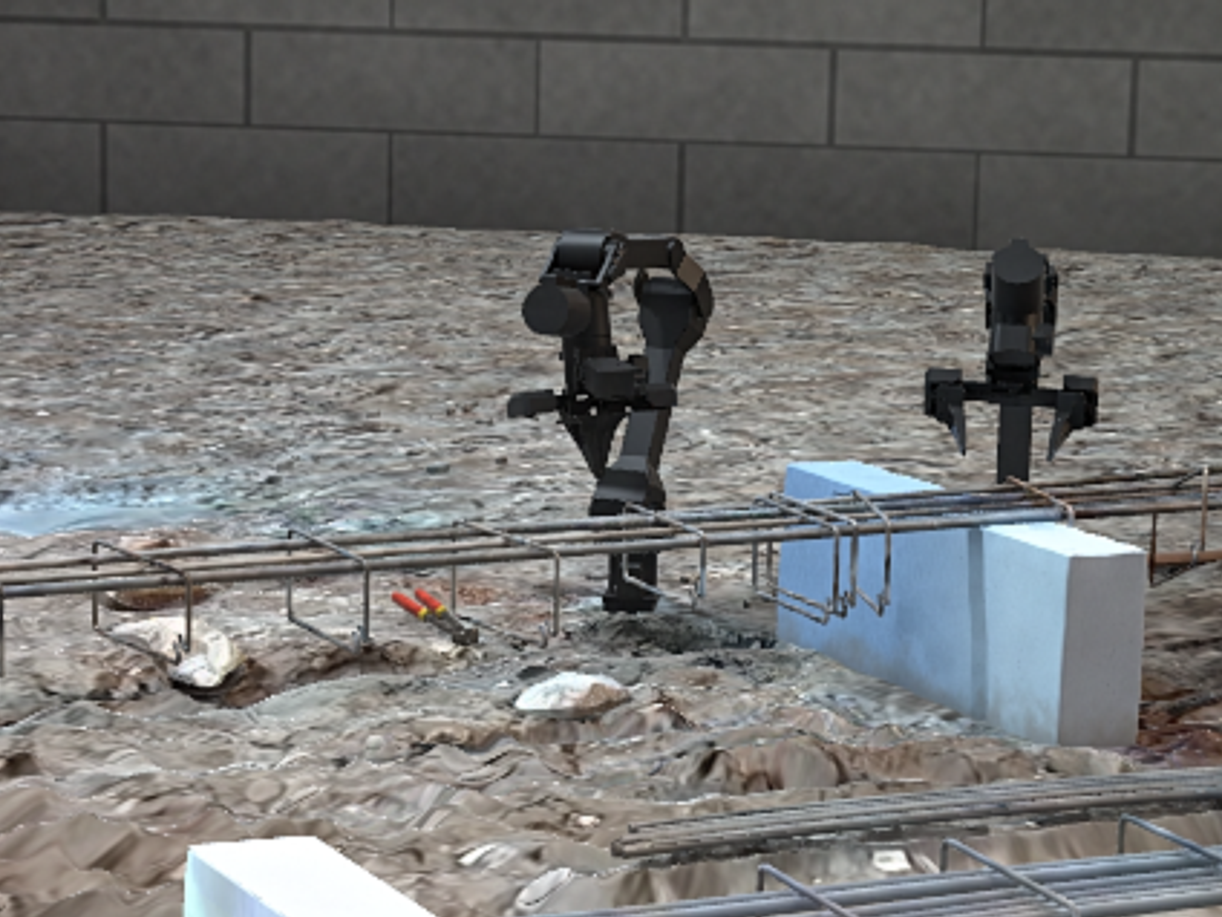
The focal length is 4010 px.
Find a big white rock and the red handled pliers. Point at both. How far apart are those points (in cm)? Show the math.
Big white rock: pixel (586, 696), depth ≈ 419.0 cm
Red handled pliers: pixel (430, 604), depth ≈ 464.7 cm
Offset in the image plane ≈ 20.9 cm
Depth offset = 464.7 − 419.0 = 45.7 cm
Straight-line distance = √(offset in the image plane² + depth offset²) = √(20.9² + 45.7²) = 50.3 cm
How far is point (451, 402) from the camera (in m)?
6.240
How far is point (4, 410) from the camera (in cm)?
608.0
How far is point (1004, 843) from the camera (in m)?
3.721
